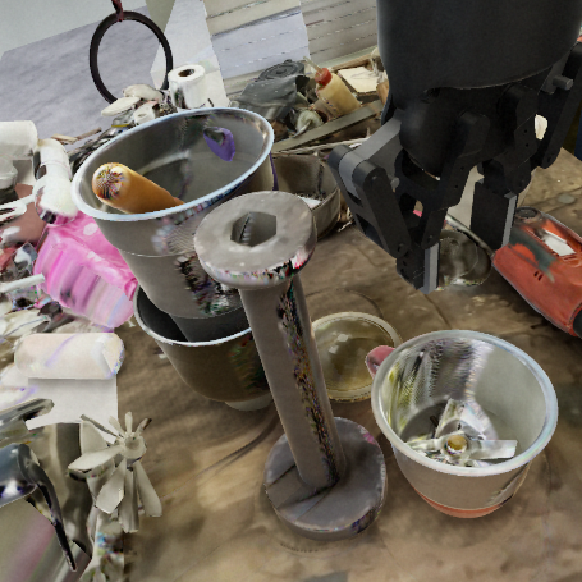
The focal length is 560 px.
Of the pair the white pvc pipe fitting at (186, 83) and the tapered round container at (516, 407), the one farther out is the white pvc pipe fitting.
The distance from the camera to the grey-brown flanged cylinder at (334, 461) is 41.0 cm.
Relative to the camera, pixel (246, 324) sits at a depth of 44.1 cm.
Between pixel (477, 156) and pixel (50, 544), the greater distance from the camera belongs to pixel (50, 544).
The depth of pixel (216, 36) is 94.4 cm.
